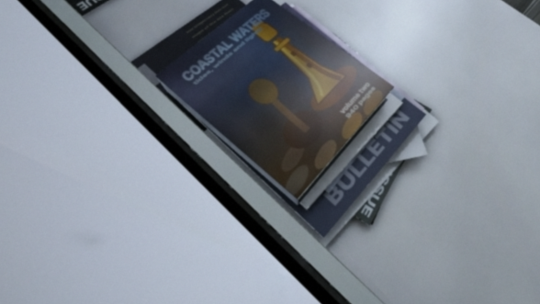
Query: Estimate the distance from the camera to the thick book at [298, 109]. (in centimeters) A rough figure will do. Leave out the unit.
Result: 42
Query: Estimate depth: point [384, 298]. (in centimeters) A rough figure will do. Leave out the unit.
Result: 43
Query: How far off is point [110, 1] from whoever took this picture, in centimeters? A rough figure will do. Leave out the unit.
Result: 59
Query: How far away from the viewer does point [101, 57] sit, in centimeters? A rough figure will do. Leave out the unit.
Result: 44
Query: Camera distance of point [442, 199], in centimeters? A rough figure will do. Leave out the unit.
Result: 46
